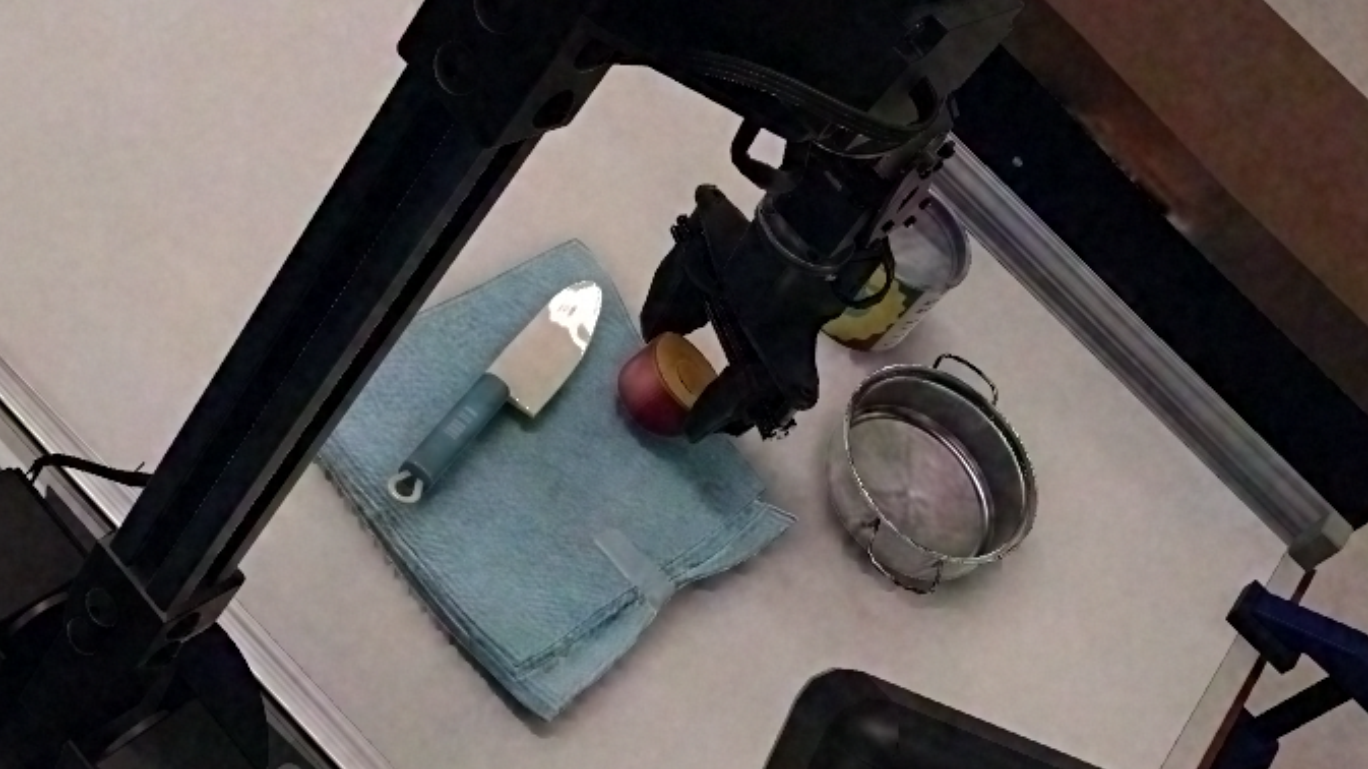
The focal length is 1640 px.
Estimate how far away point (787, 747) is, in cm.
20.9
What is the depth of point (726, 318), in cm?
62.9
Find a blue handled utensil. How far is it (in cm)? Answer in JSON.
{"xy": [545, 361], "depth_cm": 65.2}
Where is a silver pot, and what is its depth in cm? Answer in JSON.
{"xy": [901, 446], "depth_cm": 74.0}
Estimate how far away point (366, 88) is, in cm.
71.1
